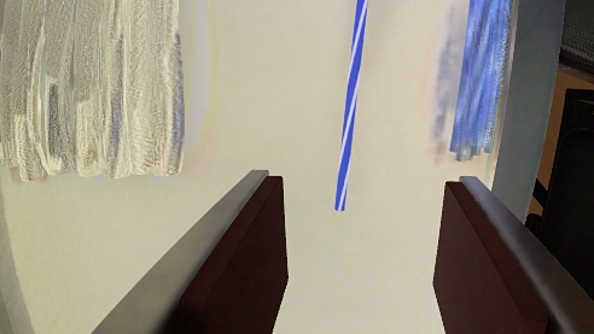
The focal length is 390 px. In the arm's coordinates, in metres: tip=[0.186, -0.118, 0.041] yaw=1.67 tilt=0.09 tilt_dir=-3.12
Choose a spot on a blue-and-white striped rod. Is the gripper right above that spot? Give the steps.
Blue-and-white striped rod: pixel (359, 41)
Spot straight below the gripper: (361, 185)
Gap right in the image ~ -0.001 m
Gap up in the image ~ 0.041 m
Image right, in the arm's axes = (cos(yaw), sin(yaw)) = (cos(1.67), sin(1.67)) = (-0.099, 0.995)
Image up, in the arm's axes = (-sin(yaw), cos(yaw)) = (-0.995, -0.099)
Move = gap right * image right + gap up * image up = -0.001 * (-0.099, 0.995) + 0.041 * (-0.995, -0.099) = (-0.041, -0.005) m
Goal = tip + move = (0.186, -0.118) + (-0.041, -0.005) = (0.145, -0.123) m
Length of the move = sqrt((-0.041)**2 + (-0.005)**2) = 0.041 m
Lined up (within 0.02 m)? 0.041 >= 0.02, so no
